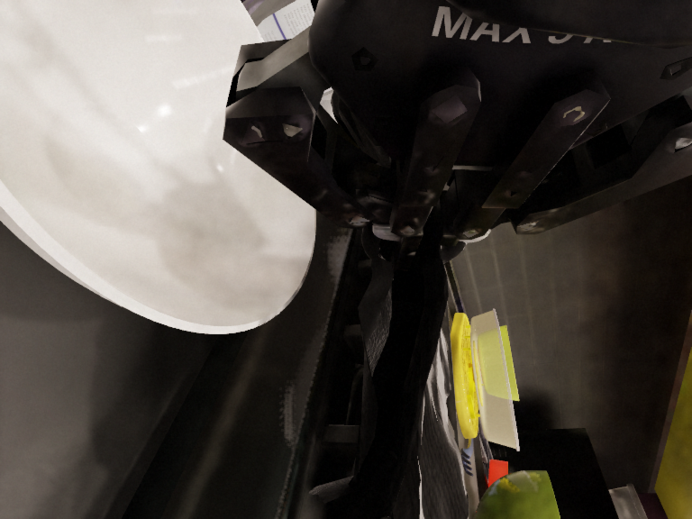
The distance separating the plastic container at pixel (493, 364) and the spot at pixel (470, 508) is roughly 0.18 m.
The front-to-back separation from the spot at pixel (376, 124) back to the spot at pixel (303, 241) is 0.12 m.
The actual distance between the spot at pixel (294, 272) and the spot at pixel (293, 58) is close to 0.12 m.
